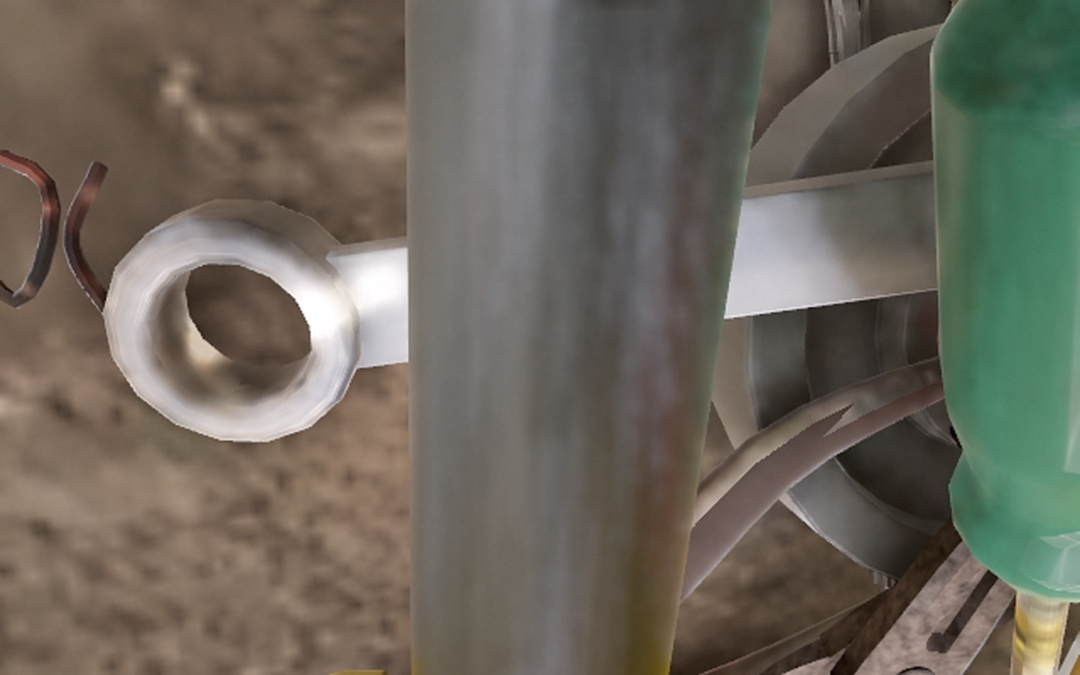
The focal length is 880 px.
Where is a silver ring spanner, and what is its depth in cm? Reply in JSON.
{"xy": [184, 378], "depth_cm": 15.8}
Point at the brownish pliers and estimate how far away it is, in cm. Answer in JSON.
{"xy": [820, 426], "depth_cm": 16.2}
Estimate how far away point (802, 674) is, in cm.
19.1
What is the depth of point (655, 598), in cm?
6.8
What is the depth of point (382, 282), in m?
0.15
